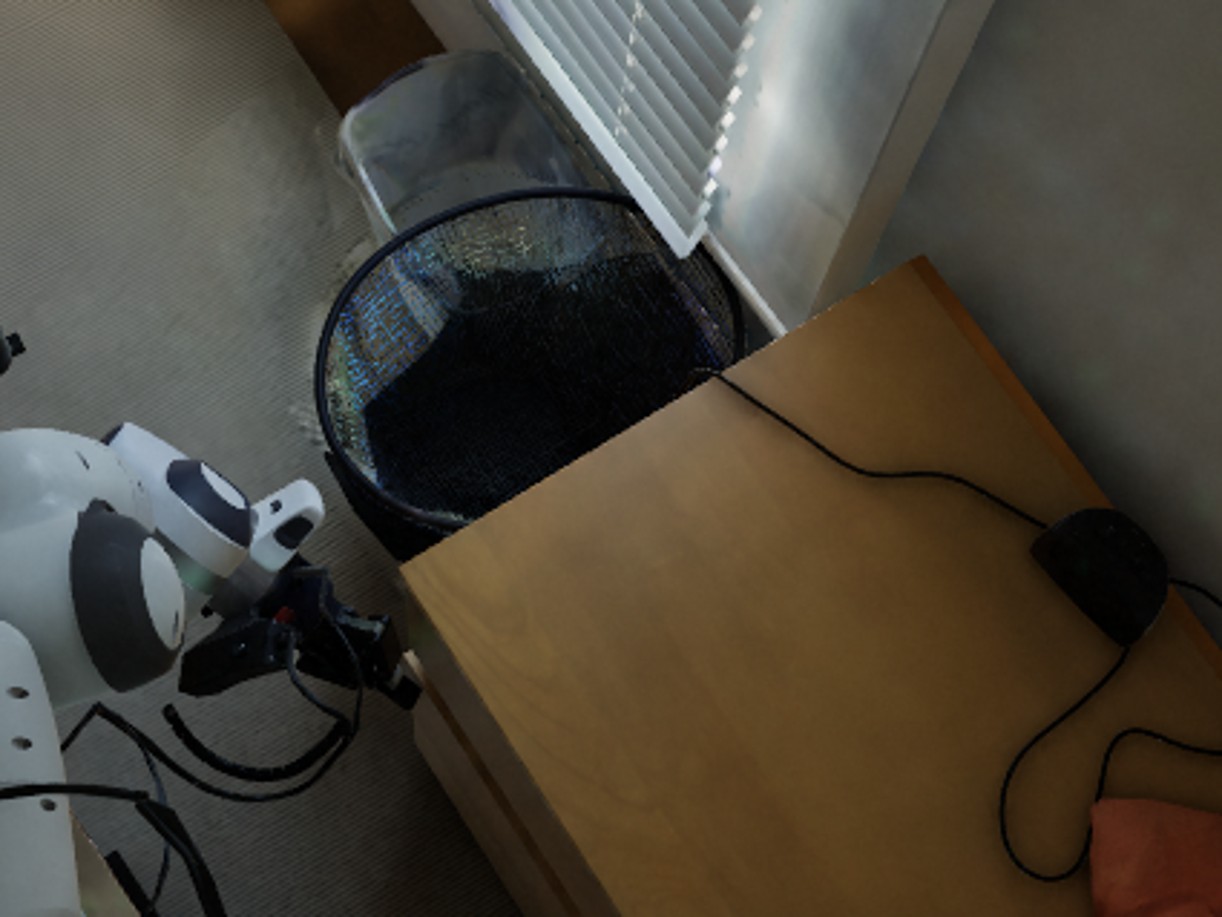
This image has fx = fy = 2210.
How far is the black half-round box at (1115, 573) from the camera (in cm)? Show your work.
True size ~ 9.6 cm
Opposite edges: (1061, 519), (1158, 616)
Size in pixels = sqrt((1158 - 1061)**2 + (616 - 519)**2) = 137 px
Depth = focal length * true size / size in pixels = 2210 * 9.6 / 137 = 154.9 cm
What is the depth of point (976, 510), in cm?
165.1
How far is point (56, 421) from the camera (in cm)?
247.4
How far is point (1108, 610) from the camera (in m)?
1.610
